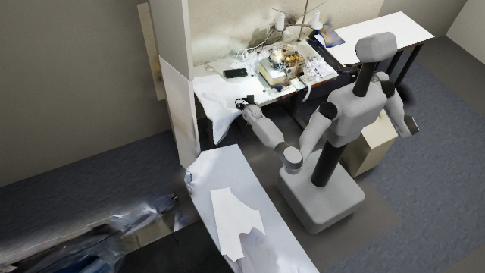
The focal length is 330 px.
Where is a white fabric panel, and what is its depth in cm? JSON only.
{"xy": [228, 205], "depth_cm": 197.1}
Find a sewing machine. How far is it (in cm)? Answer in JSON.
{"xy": [287, 56], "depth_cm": 235.4}
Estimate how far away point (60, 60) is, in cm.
206.0
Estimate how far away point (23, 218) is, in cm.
246.6
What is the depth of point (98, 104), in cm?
244.7
